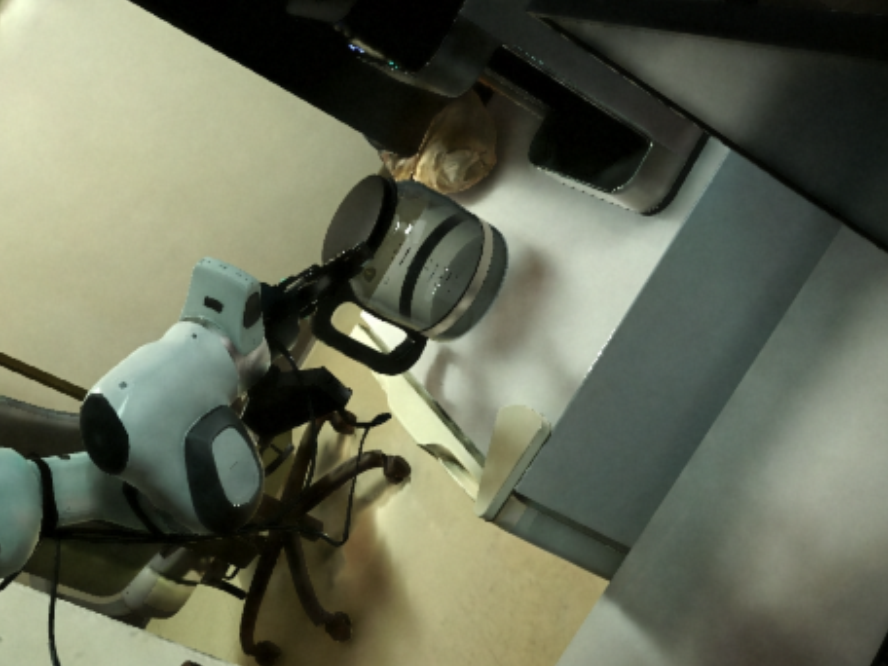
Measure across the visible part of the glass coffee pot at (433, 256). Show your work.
True size ~ 19.9 cm
Edge pixels: (358, 362), (447, 196)
Apparent size = sqrt((447 - 358)**2 + (362 - 196)**2) = 188 px
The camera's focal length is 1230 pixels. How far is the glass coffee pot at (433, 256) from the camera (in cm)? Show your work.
Distance from the camera = focal length * true size / apparent size = 1230 * 19.9 / 188 = 130.2 cm
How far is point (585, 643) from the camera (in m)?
1.135
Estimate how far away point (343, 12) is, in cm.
100.5
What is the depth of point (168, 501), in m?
1.050
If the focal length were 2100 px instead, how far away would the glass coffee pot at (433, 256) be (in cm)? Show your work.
Distance from the camera = focal length * true size / apparent size = 2100 * 19.9 / 188 = 222.3 cm
